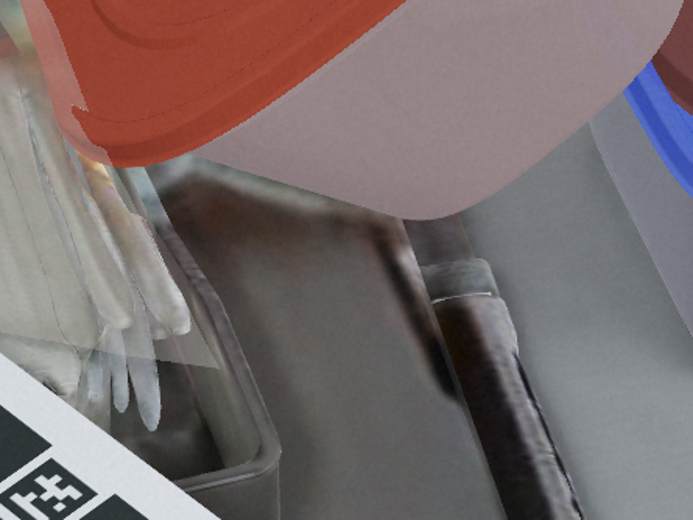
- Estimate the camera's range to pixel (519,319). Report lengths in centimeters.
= 97.5
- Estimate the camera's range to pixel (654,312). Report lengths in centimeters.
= 97.7
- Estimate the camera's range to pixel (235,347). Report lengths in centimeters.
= 84.1
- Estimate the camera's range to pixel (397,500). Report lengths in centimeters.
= 86.7
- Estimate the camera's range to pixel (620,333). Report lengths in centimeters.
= 97.1
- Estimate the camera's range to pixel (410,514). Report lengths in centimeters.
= 86.3
